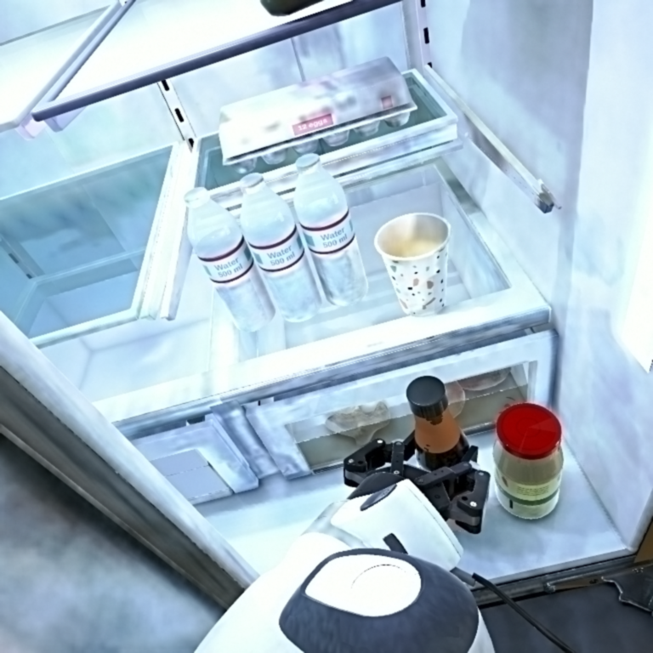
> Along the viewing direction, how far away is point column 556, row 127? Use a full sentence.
Seen from the camera, point column 556, row 127 lies at a depth of 45.7 cm.
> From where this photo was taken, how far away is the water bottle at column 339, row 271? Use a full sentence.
From the lens, the water bottle at column 339, row 271 is about 63.4 cm away.
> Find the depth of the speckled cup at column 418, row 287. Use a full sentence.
The camera is separated from the speckled cup at column 418, row 287 by 58.5 cm.
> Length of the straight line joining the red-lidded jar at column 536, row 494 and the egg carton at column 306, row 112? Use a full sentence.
The straight-line distance between the red-lidded jar at column 536, row 494 and the egg carton at column 306, row 112 is 52.4 cm.
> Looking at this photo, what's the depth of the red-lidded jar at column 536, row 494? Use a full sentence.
From where the picture was taken, the red-lidded jar at column 536, row 494 is about 56.5 cm away.
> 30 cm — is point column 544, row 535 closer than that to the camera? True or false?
False
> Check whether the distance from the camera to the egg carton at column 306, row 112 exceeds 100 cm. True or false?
False
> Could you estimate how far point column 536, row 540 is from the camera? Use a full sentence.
The distance from the camera to point column 536, row 540 is 60.3 cm.
